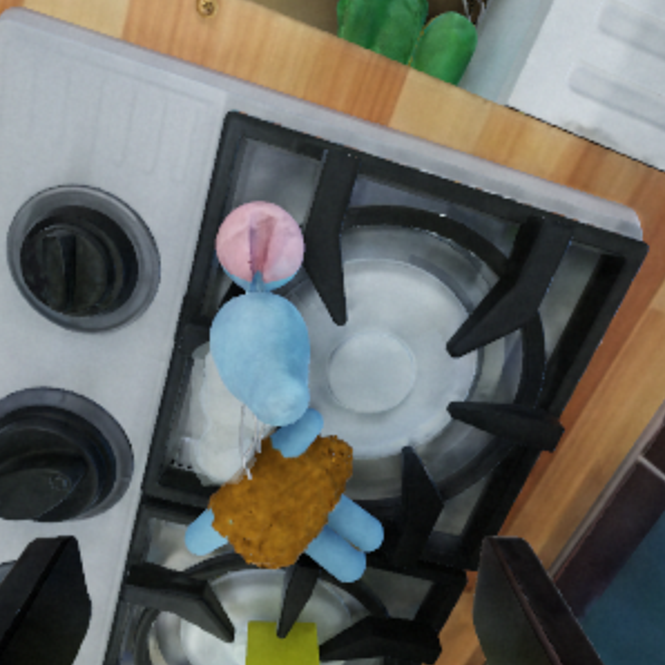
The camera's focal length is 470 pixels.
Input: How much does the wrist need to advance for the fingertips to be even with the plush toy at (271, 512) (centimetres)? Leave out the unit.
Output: 3.5
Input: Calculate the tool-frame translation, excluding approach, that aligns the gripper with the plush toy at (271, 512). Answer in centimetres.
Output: left by 0.5, then down by 2.5
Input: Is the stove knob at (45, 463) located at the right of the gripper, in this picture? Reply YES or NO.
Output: NO
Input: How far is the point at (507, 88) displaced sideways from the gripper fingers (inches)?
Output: right by 3.0
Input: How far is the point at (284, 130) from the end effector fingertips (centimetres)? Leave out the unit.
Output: 10.6
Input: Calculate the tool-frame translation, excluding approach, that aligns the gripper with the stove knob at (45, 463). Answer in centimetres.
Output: left by 8.3, then down by 2.6
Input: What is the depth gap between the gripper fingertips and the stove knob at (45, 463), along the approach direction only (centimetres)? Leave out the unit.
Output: 6.0
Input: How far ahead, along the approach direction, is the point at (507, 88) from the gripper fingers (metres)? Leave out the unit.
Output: 0.103
